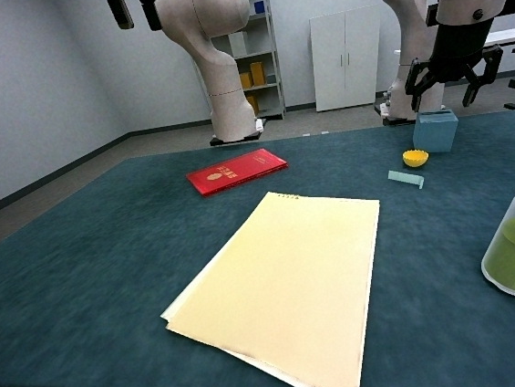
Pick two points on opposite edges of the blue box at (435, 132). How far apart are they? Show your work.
True size ≈ 10.1 cm
Opposite edges: (435, 110), (435, 152)
Size in the image = 152 − 110 = 42 px
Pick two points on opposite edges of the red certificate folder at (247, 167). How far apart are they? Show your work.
True size ≈ 22.6 cm
Opposite edges: (195, 186), (277, 157)
Size in the image = √((277 − 195)² + (186 − 157)²) = 87 px
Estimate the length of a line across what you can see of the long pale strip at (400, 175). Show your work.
True size ≈ 6.6 cm
Opposite edges: (389, 172), (422, 183)
Size in the image = √((422 − 389)² + (183 − 172)²) = 35 px
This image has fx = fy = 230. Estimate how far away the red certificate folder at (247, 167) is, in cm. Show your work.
Depth = focal length × true size / size in the image = 230 × 22.6 / 87 = 59.7 cm
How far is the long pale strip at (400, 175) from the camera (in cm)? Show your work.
Depth = focal length × true size / size in the image = 230 × 6.6 / 35 = 43.4 cm
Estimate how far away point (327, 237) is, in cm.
34.4
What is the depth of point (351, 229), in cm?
35.0
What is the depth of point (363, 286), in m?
0.27
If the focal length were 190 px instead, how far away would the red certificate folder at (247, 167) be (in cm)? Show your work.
Depth = focal length × true size / size in the image = 190 × 22.6 / 87 = 49.4 cm
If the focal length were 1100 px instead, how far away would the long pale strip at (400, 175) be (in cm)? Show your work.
Depth = focal length × true size / size in the image = 1100 × 6.6 / 35 = 207.4 cm
